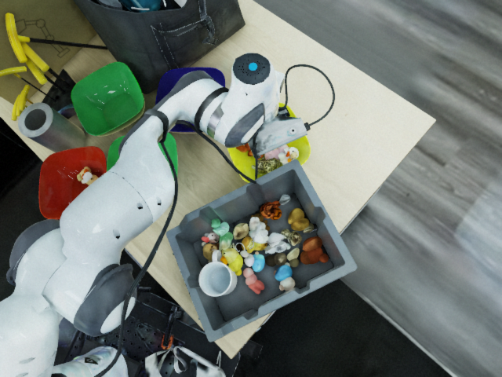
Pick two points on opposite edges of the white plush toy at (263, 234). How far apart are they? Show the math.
True size ≈ 8.2 cm
Endpoints: (249, 224), (276, 244)
Size in the image = √((276 - 249)² + (244 - 224)²) = 34 px
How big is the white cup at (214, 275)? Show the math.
True size ≈ 8.6 cm
Endpoints: (207, 264), (227, 294)
Size in the image = √((227 - 207)² + (294 - 264)²) = 36 px
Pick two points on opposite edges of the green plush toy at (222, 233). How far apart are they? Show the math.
True size ≈ 7.6 cm
Endpoints: (218, 219), (227, 248)
Size in the image = √((227 - 218)² + (248 - 219)²) = 30 px
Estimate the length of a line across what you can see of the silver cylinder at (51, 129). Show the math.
True size ≈ 10.1 cm
Endpoints: (42, 146), (61, 114)
Size in the image = √((61 - 42)² + (146 - 114)²) = 37 px
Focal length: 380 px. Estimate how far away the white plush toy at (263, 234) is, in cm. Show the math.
Distance = focal length × true size / size in the image = 380 × 8.2 / 34 = 91.6 cm
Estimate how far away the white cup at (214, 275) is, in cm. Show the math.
Distance = focal length × true size / size in the image = 380 × 8.6 / 36 = 90.8 cm
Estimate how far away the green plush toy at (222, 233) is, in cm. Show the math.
Distance = focal length × true size / size in the image = 380 × 7.6 / 30 = 96.3 cm
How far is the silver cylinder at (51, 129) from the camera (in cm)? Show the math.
Distance = focal length × true size / size in the image = 380 × 10.1 / 37 = 103.7 cm
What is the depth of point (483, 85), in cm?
191.9
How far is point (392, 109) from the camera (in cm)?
103.3
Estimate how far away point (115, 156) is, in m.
1.056
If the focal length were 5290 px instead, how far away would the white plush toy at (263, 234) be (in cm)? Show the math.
Distance = focal length × true size / size in the image = 5290 × 8.2 / 34 = 1275.8 cm
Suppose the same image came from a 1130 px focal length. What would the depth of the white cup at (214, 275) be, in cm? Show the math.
Distance = focal length × true size / size in the image = 1130 × 8.6 / 36 = 269.9 cm
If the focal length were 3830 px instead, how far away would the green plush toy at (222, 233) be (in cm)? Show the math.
Distance = focal length × true size / size in the image = 3830 × 7.6 / 30 = 970.3 cm
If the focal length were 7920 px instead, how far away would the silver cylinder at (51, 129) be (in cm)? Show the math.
Distance = focal length × true size / size in the image = 7920 × 10.1 / 37 = 2161.9 cm
